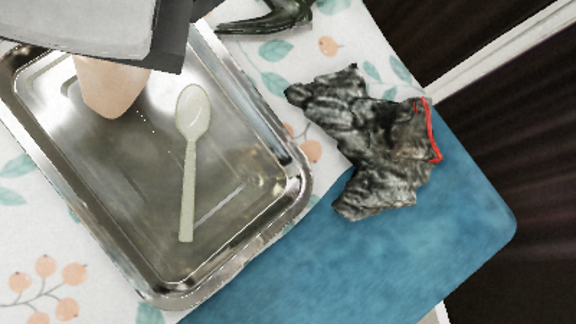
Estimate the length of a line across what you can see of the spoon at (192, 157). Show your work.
True size ≈ 13.8 cm
Edge pixels: (192, 83), (192, 241)
Size in the image = 241 - 83 = 158 px
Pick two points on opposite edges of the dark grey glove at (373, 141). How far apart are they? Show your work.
True size ≈ 13.9 cm
Edge pixels: (347, 66), (396, 207)
Size in the image = sqrt((396 - 347)^2 + (207 - 66)^2) = 149 px
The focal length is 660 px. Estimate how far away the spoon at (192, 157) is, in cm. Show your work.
Distance = focal length * true size / size in the image = 660 * 13.8 / 158 = 57.6 cm
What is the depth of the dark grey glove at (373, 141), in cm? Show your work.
Distance = focal length * true size / size in the image = 660 * 13.9 / 149 = 61.6 cm
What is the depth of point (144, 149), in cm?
57.1
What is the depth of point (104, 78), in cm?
44.7
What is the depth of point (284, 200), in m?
0.594
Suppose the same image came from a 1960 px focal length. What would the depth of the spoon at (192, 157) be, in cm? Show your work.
Distance = focal length * true size / size in the image = 1960 * 13.8 / 158 = 171.2 cm
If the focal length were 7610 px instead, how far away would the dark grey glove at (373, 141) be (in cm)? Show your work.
Distance = focal length * true size / size in the image = 7610 * 13.9 / 149 = 709.9 cm
